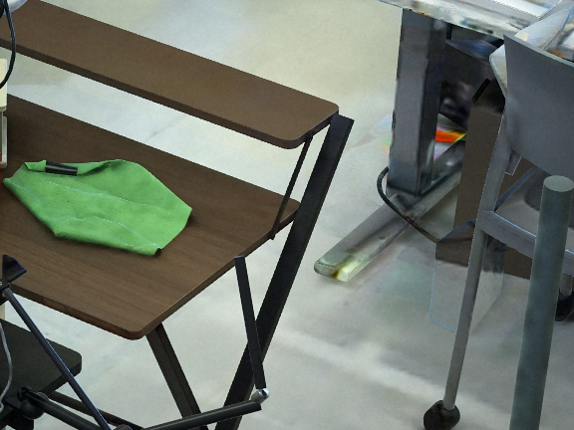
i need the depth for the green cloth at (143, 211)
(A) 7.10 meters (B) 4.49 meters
B
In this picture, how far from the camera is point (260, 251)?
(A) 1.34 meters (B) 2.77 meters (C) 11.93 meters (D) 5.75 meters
D
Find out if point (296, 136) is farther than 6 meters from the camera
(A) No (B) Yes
A
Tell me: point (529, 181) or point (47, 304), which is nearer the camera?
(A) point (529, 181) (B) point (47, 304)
B
